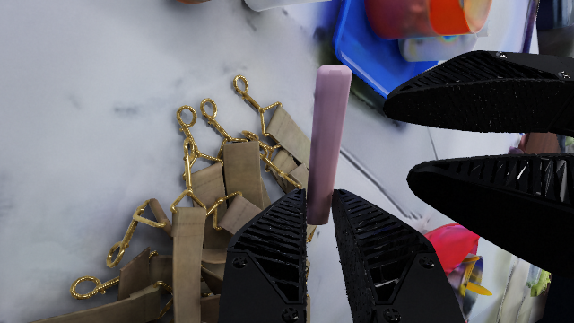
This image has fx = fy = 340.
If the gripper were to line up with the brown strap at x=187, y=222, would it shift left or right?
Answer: Left.
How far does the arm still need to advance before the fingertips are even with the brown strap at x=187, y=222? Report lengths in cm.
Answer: 7.1 cm.
